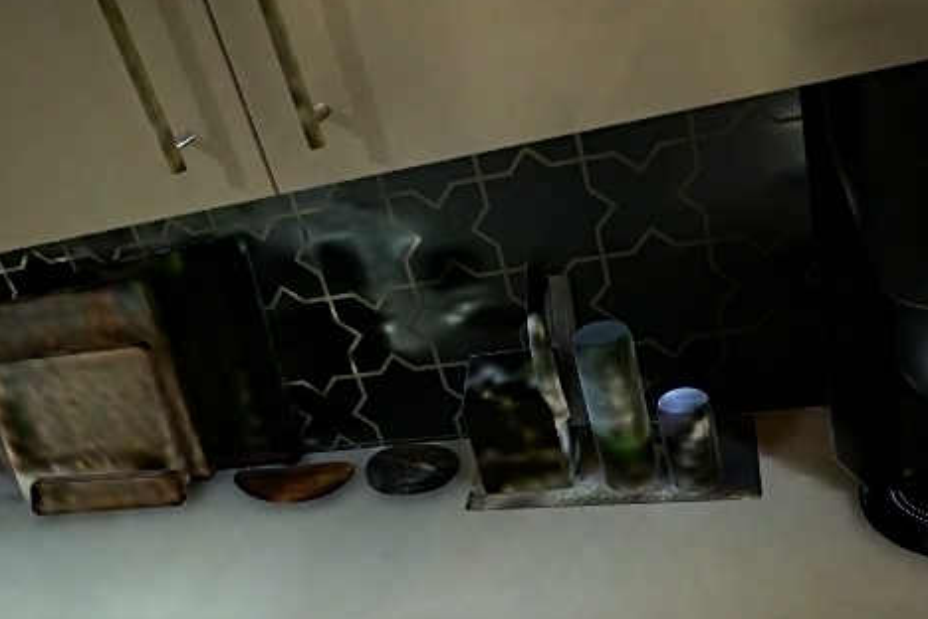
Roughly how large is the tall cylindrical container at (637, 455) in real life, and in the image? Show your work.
Actual size ≈ 18.3 cm
Edges: (597, 321), (633, 491)
Size in pixels = sqrt((633 - 597)^2 + (491 - 321)^2) = 174 px
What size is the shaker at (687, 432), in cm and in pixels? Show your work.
Actual size ≈ 10.4 cm
Edges: (680, 388), (697, 491)
Size in pixels = sqrt((697 - 680)^2 + (491 - 388)^2) = 104 px
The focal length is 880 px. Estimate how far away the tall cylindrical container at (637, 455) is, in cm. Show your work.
Depth = focal length * actual size / size in pixels = 880 * 18.3 / 174 = 92.6 cm
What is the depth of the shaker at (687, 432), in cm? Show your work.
Depth = focal length * actual size / size in pixels = 880 * 10.4 / 104 = 88.0 cm
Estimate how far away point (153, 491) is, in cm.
113.1
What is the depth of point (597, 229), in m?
0.907
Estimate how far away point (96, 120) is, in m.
0.606
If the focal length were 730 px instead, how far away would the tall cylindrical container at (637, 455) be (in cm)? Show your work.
Depth = focal length * actual size / size in pixels = 730 * 18.3 / 174 = 76.8 cm
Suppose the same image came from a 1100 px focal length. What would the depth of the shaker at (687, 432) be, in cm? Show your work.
Depth = focal length * actual size / size in pixels = 1100 * 10.4 / 104 = 110.0 cm
